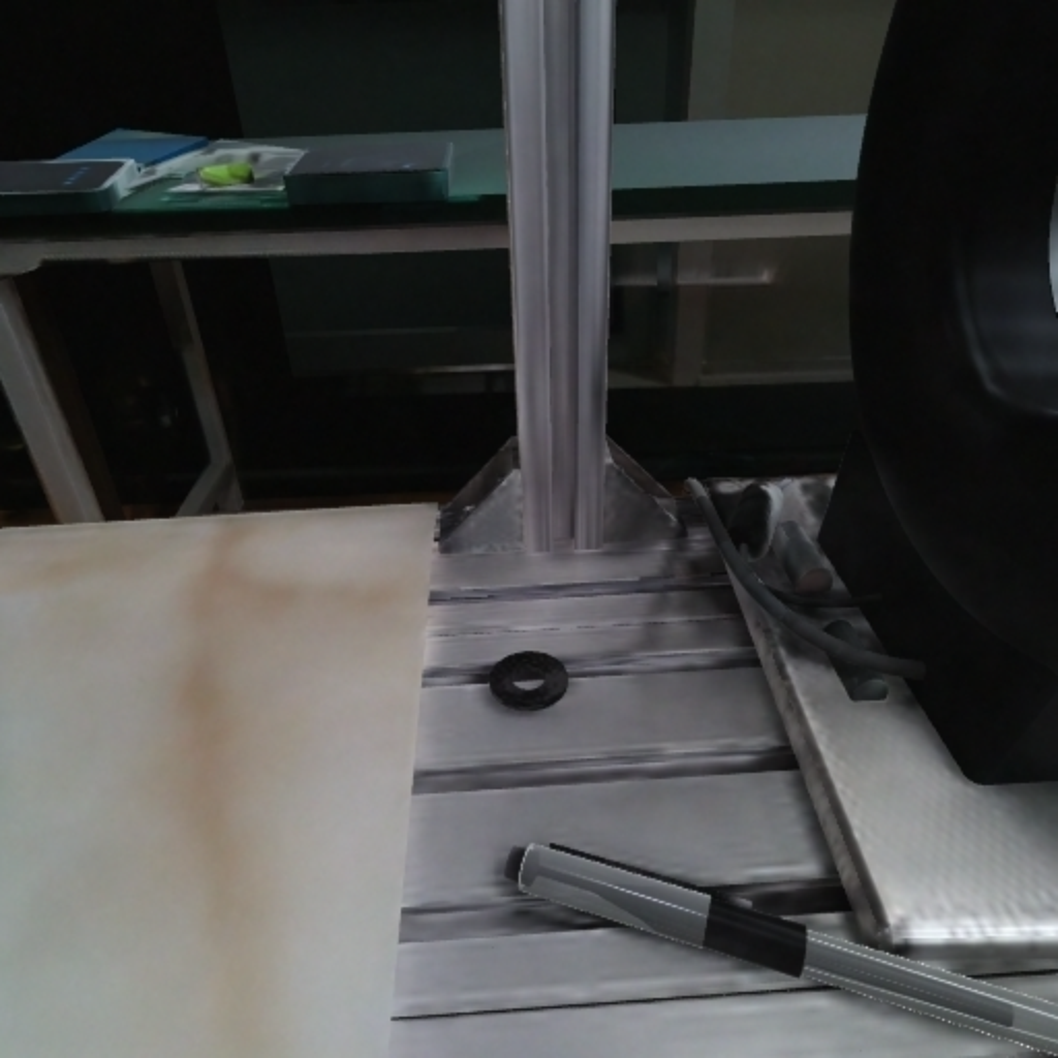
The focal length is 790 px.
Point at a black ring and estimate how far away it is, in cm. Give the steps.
Pixel: (513, 693)
Endpoints: (490, 680), (568, 680)
Size in the image = 568 - 490 = 78 px
True size ≈ 2.4 cm
Distance = focal length × true size / size in the image = 790 × 2.4 / 78 = 24.3 cm
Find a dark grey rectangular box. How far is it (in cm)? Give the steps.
Pixel: (426, 180)
Endpoints: (283, 175), (454, 171)
Size in the image = √((454 - 283)² + (175 - 171)²) = 171 px
True size ≈ 18.9 cm
Distance = focal length × true size / size in the image = 790 × 18.9 / 171 = 87.3 cm
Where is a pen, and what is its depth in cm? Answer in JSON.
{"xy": [949, 1003], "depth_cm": 15.4}
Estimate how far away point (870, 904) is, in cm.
17.3
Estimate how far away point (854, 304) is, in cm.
26.0
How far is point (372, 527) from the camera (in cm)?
31.4
